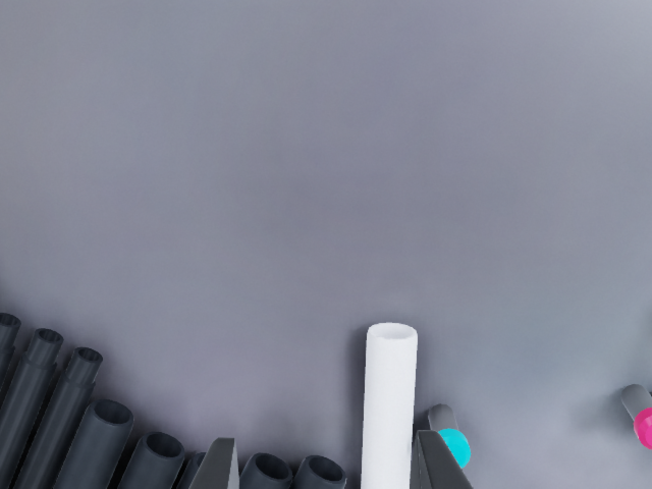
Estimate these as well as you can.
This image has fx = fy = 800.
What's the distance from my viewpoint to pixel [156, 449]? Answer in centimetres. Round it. 16
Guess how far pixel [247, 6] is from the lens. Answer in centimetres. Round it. 14
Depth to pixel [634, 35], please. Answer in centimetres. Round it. 14
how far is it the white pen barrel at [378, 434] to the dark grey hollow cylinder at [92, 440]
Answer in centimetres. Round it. 5
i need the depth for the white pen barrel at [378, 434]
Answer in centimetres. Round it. 15
